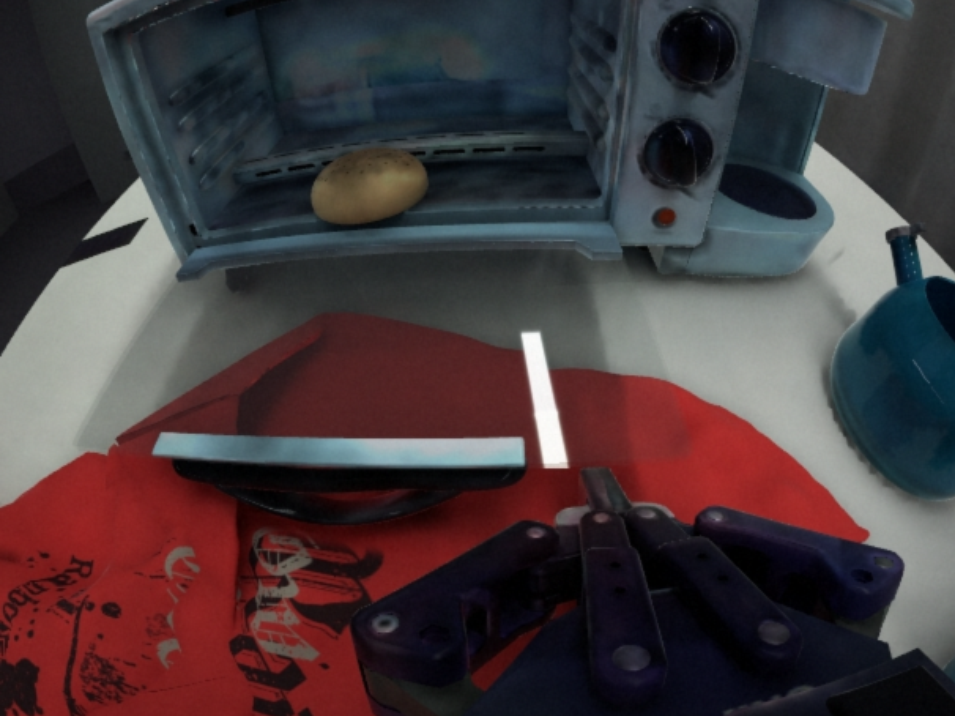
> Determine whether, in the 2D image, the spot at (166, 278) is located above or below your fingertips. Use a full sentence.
The spot at (166, 278) appears above the fingertips in the 2D image.
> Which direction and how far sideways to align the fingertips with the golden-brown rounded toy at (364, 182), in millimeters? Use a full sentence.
The left/right displacement of the golden-brown rounded toy at (364, 182) relative to the tool tip is 103 millimeters to the left.
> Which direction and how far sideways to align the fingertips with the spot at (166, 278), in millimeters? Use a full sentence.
The left/right displacement of the spot at (166, 278) relative to the tool tip is 297 millimeters to the left.
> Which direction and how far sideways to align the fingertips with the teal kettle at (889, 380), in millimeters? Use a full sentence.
The left/right displacement of the teal kettle at (889, 380) relative to the tool tip is 152 millimeters to the right.
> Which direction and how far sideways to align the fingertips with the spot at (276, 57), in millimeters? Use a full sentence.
The left/right displacement of the spot at (276, 57) relative to the tool tip is 211 millimeters to the left.
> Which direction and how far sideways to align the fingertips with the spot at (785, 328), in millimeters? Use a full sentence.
The left/right displacement of the spot at (785, 328) relative to the tool tip is 141 millimeters to the right.
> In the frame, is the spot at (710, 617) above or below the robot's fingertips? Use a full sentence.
The spot at (710, 617) appears below the robot's fingertips in the frame.
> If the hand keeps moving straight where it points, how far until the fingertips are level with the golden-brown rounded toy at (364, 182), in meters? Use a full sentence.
The fingertips would draw level with the golden-brown rounded toy at (364, 182) after a forward move of 0.079 meters.
